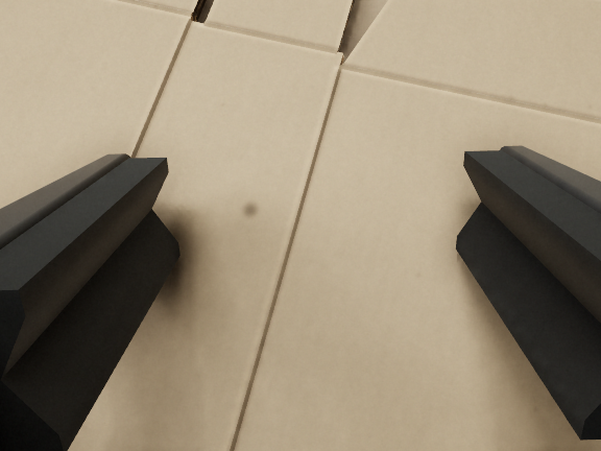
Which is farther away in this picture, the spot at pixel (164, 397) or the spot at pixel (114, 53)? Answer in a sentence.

For the spot at pixel (164, 397) versus the spot at pixel (114, 53), the deeper object is the spot at pixel (114, 53).

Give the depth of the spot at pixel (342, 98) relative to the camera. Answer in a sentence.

The depth at the spot at pixel (342, 98) is 0.120 m.

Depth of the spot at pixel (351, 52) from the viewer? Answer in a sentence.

The spot at pixel (351, 52) is at a depth of 0.130 m.

